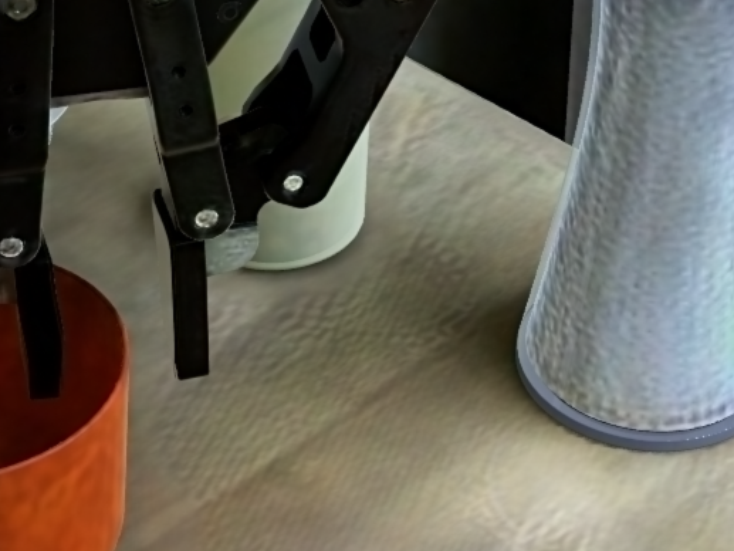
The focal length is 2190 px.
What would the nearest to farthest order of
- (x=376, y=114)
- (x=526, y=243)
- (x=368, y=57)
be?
(x=368, y=57) < (x=526, y=243) < (x=376, y=114)

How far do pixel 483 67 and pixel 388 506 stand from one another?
57.2 cm

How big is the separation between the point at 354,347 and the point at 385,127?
0.308ft

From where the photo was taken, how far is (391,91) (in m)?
0.621

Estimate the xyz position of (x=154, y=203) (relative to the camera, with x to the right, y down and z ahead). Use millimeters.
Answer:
(-44, -15, 458)

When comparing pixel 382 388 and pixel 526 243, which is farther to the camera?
pixel 526 243

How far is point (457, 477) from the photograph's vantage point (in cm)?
49.9

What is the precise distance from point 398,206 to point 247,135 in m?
0.137

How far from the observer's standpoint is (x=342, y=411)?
516mm

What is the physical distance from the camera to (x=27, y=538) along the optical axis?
17.36 inches

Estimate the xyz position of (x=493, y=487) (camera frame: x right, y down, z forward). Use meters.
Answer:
(0.029, 0.048, 0.497)

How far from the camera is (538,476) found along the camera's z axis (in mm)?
500

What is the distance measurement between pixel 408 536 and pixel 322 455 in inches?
1.26

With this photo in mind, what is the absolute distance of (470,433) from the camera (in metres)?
0.511

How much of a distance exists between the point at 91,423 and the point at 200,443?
73 millimetres

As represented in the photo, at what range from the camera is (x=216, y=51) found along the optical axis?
1.375ft

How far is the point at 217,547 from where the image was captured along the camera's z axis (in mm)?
481

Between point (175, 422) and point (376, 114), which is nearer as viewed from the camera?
point (175, 422)

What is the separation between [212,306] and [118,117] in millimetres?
87

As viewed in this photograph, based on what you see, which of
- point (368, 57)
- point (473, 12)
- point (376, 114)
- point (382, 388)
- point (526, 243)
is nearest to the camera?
point (368, 57)

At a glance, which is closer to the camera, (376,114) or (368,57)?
(368,57)

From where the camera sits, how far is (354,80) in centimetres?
42.6

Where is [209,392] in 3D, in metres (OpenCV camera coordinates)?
(-0.037, 0.028, 0.521)
